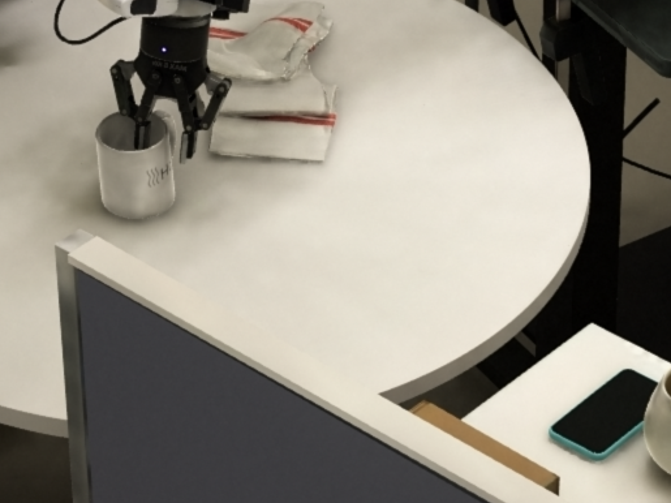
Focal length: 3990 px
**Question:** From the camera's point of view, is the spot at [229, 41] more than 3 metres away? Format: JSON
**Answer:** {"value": true}

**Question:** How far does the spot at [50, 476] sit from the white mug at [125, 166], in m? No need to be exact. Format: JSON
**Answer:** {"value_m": 0.9}

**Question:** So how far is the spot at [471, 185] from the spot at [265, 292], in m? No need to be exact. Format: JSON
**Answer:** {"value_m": 0.3}

